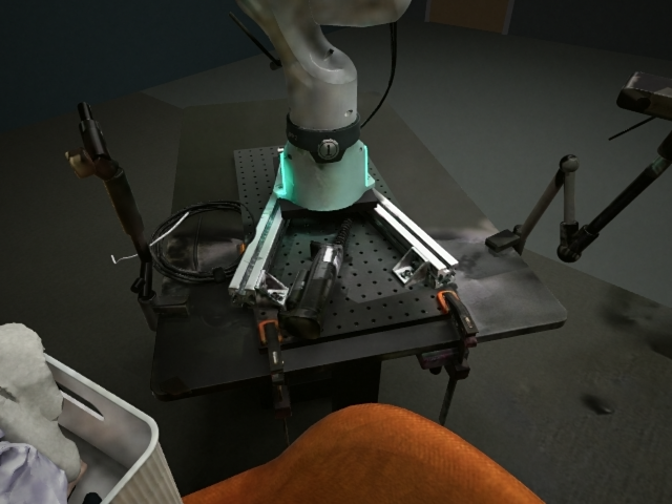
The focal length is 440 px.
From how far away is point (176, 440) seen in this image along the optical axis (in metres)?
1.28

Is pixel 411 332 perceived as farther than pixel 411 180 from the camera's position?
No

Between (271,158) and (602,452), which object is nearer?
(271,158)

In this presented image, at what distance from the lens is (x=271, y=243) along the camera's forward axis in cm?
70.8

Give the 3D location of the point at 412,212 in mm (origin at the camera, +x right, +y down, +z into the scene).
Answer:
(150, -78, 868)

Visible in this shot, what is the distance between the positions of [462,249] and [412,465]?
0.41 m

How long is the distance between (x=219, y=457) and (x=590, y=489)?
1.01 meters

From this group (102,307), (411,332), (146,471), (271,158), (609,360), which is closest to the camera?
(146,471)

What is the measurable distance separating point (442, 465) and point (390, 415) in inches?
2.90

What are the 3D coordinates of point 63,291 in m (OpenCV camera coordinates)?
(-1.092, 0.158, 1.766)

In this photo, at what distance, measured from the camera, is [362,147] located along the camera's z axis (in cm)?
75.6

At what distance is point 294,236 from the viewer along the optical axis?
2.583ft

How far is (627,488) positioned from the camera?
1.17m

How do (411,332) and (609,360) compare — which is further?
(609,360)

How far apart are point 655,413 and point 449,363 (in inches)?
44.10

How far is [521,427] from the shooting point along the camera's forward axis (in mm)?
1304

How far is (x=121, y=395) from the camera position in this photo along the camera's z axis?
139.9 cm

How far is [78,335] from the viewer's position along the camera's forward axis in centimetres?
159.0

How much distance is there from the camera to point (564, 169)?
653 mm

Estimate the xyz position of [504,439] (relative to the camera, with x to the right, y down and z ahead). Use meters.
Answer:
(0.489, 0.544, 1.277)

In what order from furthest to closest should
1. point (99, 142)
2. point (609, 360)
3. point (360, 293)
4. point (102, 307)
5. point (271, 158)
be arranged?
point (102, 307), point (609, 360), point (271, 158), point (360, 293), point (99, 142)

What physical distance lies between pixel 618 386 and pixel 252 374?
1.34 m

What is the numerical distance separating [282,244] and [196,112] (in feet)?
2.30
